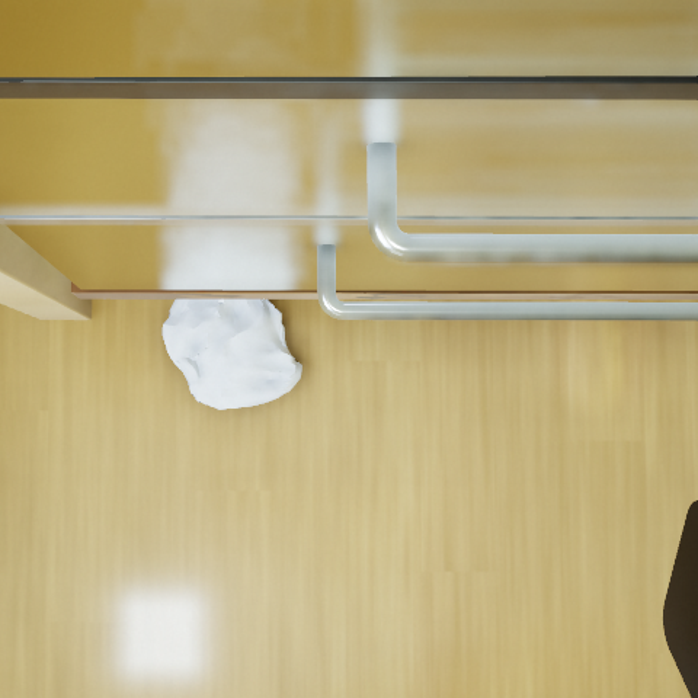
Question: Can you tell how far the drawer at (77, 157) is from the camera in cm?
Answer: ~40 cm

Question: How far in front of the end effector tip, along its axis, is pixel (217, 197) in cm?
Answer: ~32 cm

Question: how far forward along the approach axis is pixel (692, 21) relative to the finger tips
Measure in cm.
Answer: ~14 cm

Question: left/right + up/down from the tool axis to pixel (692, 21)
Measure in cm.
Answer: 10 cm to the right / 3 cm up

Question: L/R offset to the drawer at (77, 157) from the tips in cm?
Answer: 7 cm to the left

